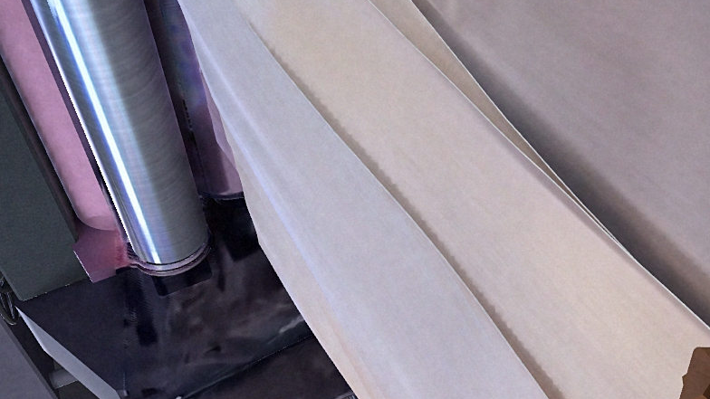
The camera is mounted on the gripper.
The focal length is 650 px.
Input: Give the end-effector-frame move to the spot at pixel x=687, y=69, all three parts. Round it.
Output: Right 13 cm, up 1 cm, forward 18 cm
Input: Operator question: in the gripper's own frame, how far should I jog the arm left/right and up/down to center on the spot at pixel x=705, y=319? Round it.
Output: Right 17 cm, down 9 cm
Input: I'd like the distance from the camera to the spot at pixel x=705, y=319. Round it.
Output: Around 28 cm
